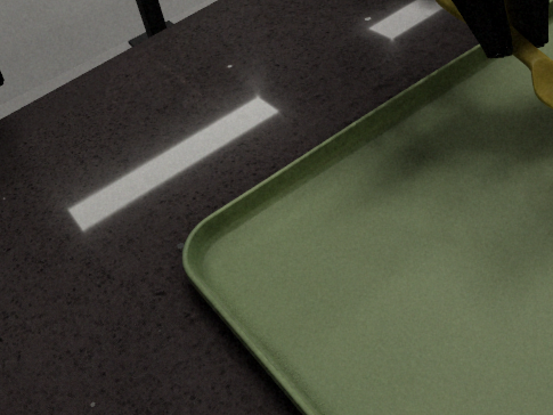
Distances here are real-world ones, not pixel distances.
distance from the spot at (543, 201) to the spot at (403, 198)	72 millimeters
the spot at (243, 236) observed depth	434 millimeters
larger camera distance the spot at (471, 316) or the spot at (509, 82)	The spot at (509, 82)
camera-to-spot at (234, 267) distance	419 millimeters
the spot at (543, 201) camera depth	413 millimeters
camera depth of the spot at (515, 204)	415 millimeters
